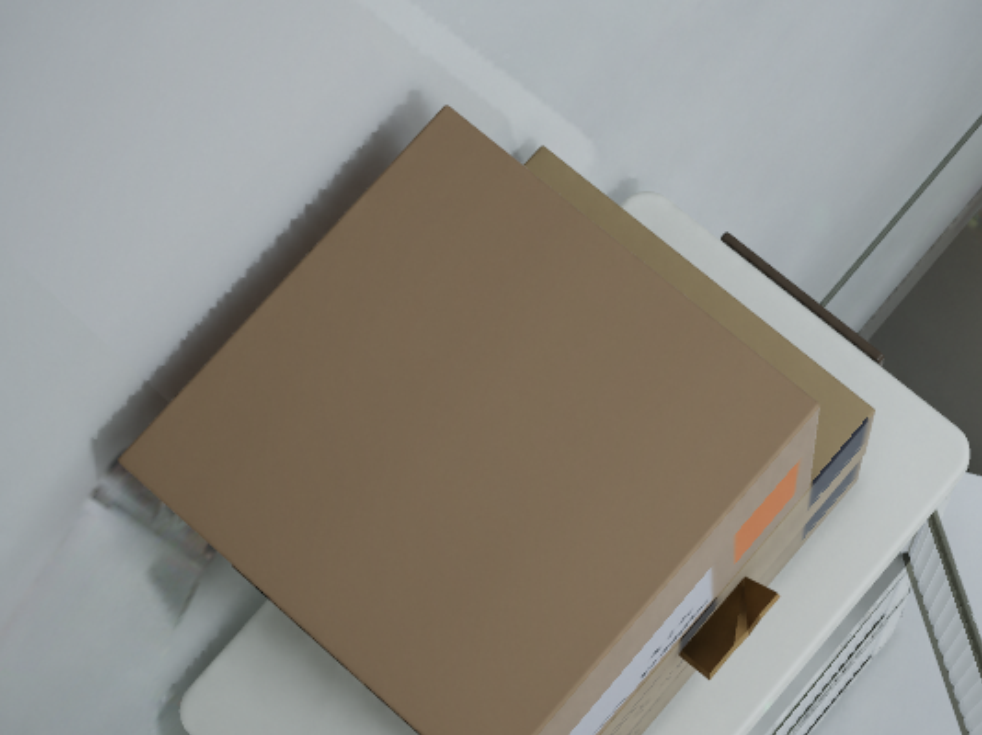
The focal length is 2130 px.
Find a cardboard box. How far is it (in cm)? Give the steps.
Location: (420, 487)
Opposite edges: (289, 271), (687, 630)
Size in the image = √((687 - 289)² + (630 - 271)²) = 536 px
Actual size ≈ 27.4 cm
Distance = focal length · actual size / size in the image = 2130 · 27.4 / 536 = 108.9 cm
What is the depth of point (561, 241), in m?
1.032
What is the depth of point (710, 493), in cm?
99.3
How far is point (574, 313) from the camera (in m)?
1.022
